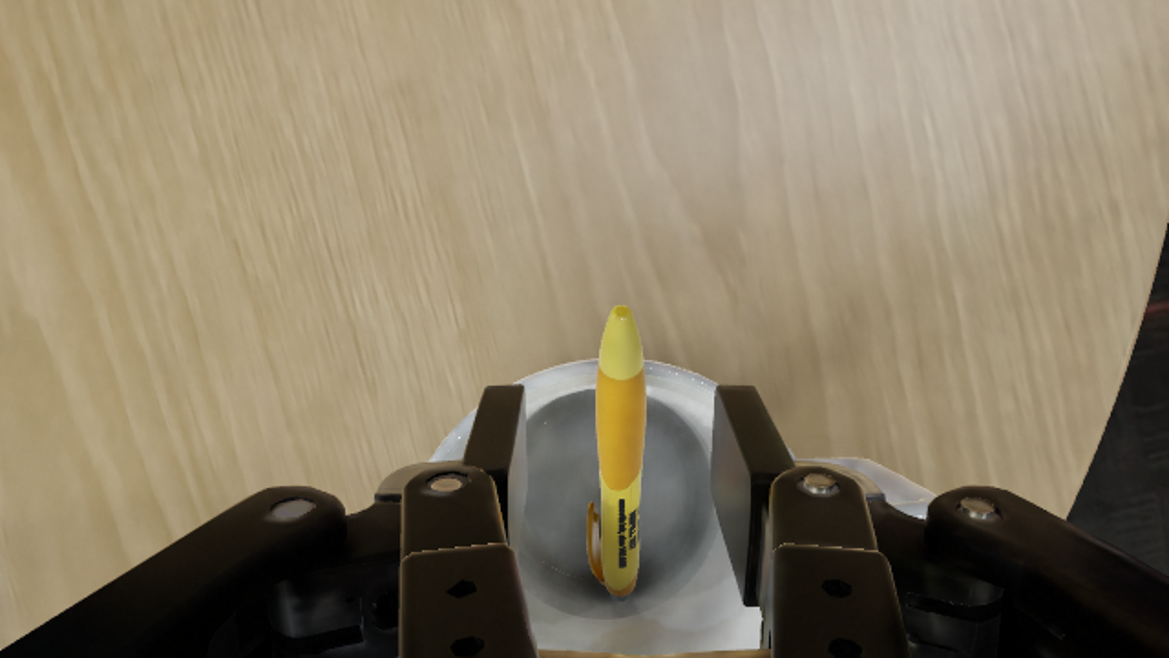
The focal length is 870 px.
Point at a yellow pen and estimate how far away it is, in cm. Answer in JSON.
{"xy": [620, 525], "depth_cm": 22.2}
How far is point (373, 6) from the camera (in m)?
0.271
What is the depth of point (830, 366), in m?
0.276
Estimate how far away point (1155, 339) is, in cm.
101.9
